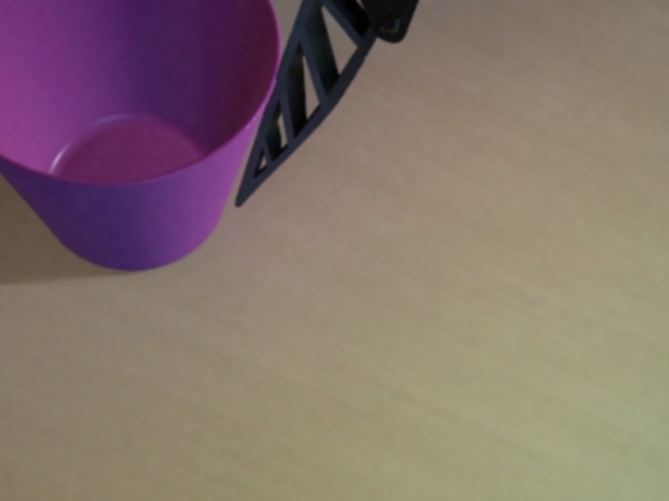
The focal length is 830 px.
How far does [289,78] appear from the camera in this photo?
0.195 metres

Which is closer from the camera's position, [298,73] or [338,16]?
[338,16]

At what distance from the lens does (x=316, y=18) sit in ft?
0.647

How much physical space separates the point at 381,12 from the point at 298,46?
0.023 m

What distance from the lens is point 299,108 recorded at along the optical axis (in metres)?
0.205

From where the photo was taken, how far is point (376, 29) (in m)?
0.175

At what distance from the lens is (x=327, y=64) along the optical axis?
0.199m

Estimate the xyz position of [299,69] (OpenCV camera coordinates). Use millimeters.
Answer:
(-9, -45, 205)

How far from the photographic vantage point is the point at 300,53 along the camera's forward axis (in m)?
0.200

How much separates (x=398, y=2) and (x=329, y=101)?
0.029m

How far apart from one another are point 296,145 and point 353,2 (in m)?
0.037

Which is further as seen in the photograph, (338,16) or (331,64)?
(331,64)

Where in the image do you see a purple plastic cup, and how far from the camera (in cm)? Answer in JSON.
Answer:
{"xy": [156, 88], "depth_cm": 26.0}

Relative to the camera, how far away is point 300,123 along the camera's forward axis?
0.206m

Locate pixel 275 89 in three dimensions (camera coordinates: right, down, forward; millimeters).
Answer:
(-14, -37, 192)

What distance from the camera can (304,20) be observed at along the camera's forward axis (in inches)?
7.23
